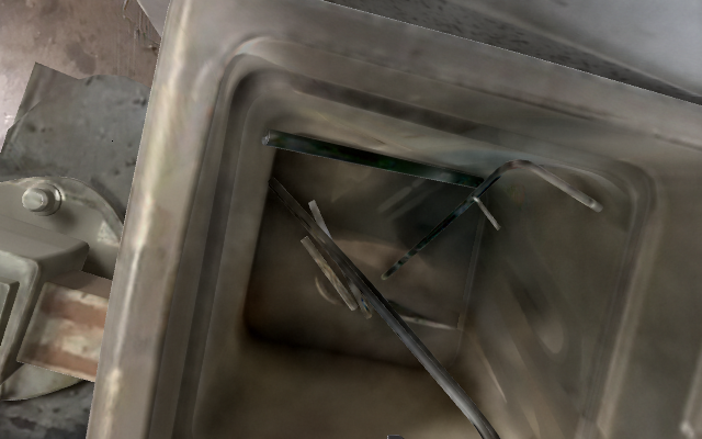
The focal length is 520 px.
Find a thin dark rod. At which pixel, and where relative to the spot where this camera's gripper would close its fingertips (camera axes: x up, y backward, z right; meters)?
[408,256], offset (0.031, -0.163, 0.031)

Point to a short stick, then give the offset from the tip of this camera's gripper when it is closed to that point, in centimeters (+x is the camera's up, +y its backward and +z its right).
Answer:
[306,240], offset (3.8, -18.0, -2.4)

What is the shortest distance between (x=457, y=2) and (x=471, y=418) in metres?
0.167

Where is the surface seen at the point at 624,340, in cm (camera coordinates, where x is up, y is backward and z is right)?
(-4.6, -19.4, 10.3)

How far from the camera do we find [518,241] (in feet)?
0.882

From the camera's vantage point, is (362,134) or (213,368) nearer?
(213,368)

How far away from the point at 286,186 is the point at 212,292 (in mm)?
125

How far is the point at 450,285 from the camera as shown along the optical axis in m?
0.307

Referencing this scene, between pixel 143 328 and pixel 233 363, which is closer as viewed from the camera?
pixel 143 328

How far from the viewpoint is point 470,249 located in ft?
1.007

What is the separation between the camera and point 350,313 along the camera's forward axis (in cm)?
29.9

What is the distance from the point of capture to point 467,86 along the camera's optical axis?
14.1cm

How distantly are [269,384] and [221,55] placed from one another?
0.166 m

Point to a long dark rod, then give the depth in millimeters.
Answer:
(313, 144), 226 millimeters

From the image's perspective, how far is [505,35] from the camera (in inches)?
6.65

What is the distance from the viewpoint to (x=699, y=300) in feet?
0.551

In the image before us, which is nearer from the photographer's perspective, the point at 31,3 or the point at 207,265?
the point at 207,265

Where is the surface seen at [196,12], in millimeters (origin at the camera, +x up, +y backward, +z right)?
(51, -128, -38)

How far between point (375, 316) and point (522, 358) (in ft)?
0.286

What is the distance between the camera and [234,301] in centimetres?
23.4
